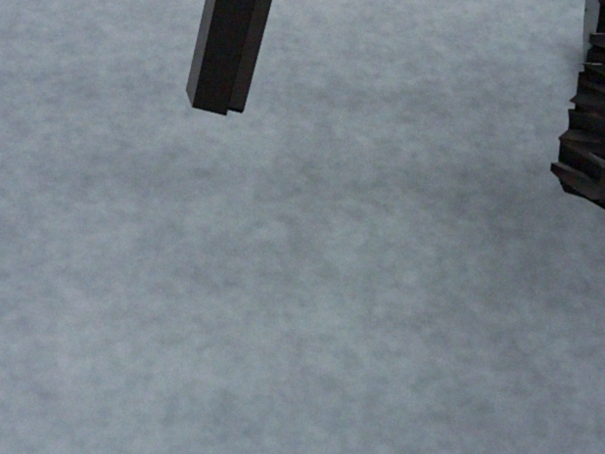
Q: Find the real distance, not the image one, between the point at (91, 194) and the point at (357, 84).
A: 8.4 inches.
Q: Check whether the distance from the camera to the point at (415, 369) is below 20 inches.
A: No.
Q: Please compute the straight-line distance between the point at (566, 171) and the point at (415, 369).
A: 18.9 inches.
Q: I need to know: is the point at (477, 443) over 20 inches from the camera?
A: Yes.
